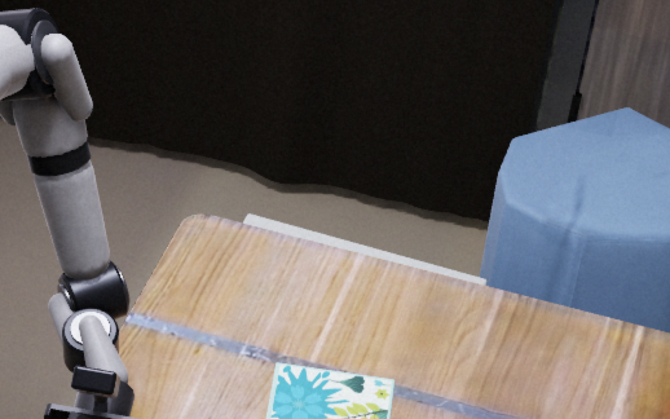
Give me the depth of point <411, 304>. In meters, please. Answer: Approx. 2.39m
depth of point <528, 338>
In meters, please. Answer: Approx. 2.36m
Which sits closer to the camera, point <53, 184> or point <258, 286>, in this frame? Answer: Point <53, 184>
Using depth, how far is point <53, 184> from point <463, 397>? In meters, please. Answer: Approx. 0.53m
